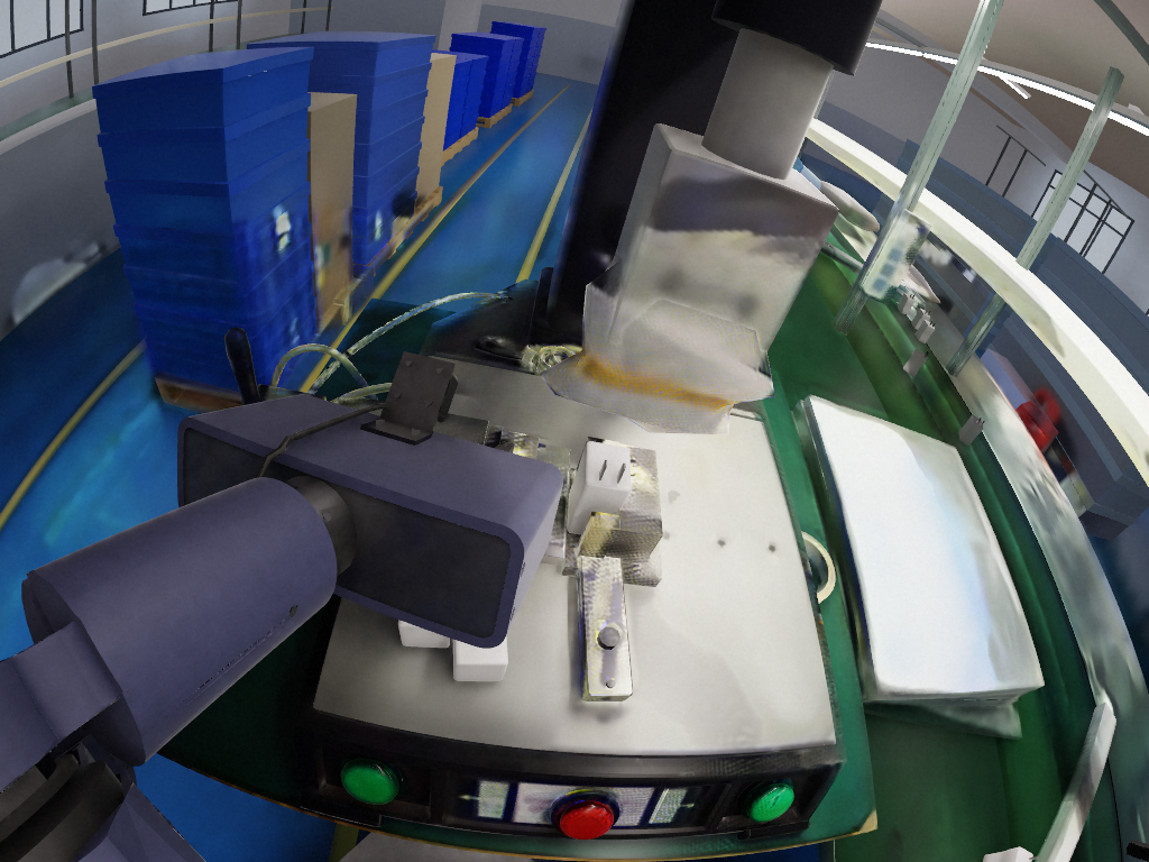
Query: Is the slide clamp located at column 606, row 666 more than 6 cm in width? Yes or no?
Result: no
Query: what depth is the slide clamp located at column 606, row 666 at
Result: 31.6 cm
